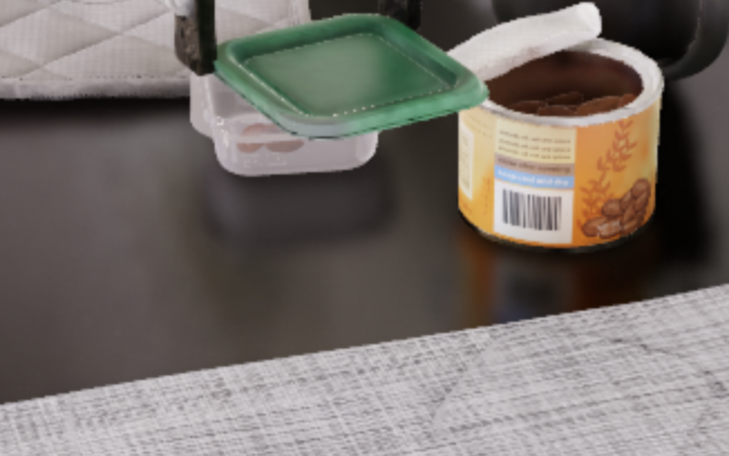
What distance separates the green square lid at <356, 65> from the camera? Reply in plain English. Looks like 90.3 cm.
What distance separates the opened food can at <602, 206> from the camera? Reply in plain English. Looks like 97.8 cm.
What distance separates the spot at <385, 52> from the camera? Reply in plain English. Looks like 91.5 cm.
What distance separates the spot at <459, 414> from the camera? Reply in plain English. Looks like 87.7 cm.
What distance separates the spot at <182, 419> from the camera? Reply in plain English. Looks like 87.1 cm.
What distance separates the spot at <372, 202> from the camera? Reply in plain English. Looks like 102.6 cm.
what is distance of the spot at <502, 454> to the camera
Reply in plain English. Roughly 85.3 cm.
